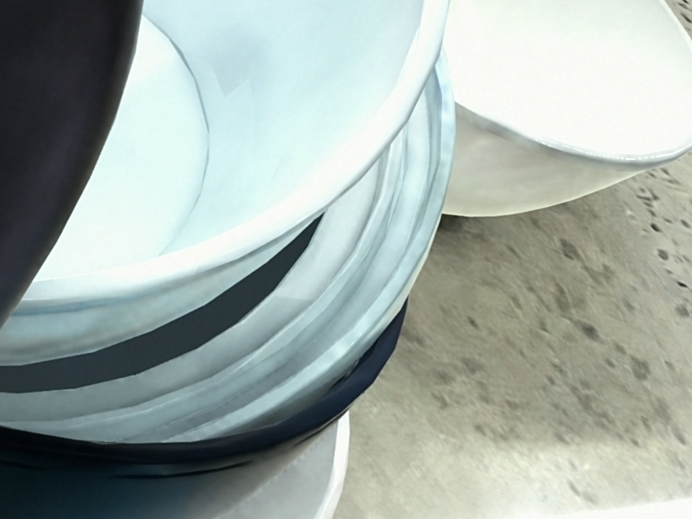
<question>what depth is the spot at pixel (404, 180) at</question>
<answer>39.8 centimetres, roughly.</answer>
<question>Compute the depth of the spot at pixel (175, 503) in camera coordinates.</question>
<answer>34.7 centimetres or so.</answer>
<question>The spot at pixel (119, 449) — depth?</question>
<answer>Estimated at 33.0 centimetres.</answer>
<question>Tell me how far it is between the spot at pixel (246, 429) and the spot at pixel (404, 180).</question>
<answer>~6.0 centimetres</answer>
